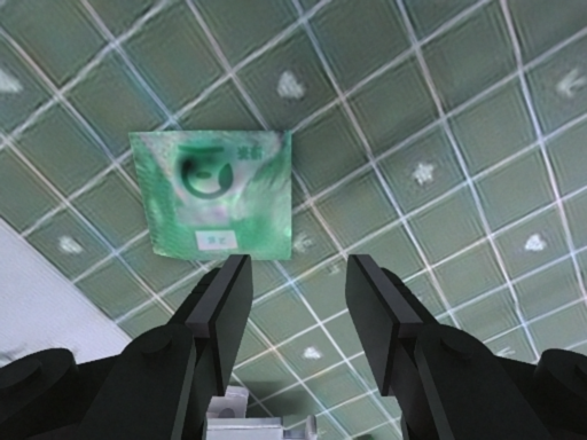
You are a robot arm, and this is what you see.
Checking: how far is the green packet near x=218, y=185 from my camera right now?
14.4 cm.
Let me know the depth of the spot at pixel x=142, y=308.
17.9 cm.
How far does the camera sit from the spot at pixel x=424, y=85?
13.3 cm.
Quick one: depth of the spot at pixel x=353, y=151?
14.4 cm.
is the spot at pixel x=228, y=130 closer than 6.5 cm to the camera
No.
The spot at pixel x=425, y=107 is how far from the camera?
13.7 cm.
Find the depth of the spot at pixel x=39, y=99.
13.4 cm.
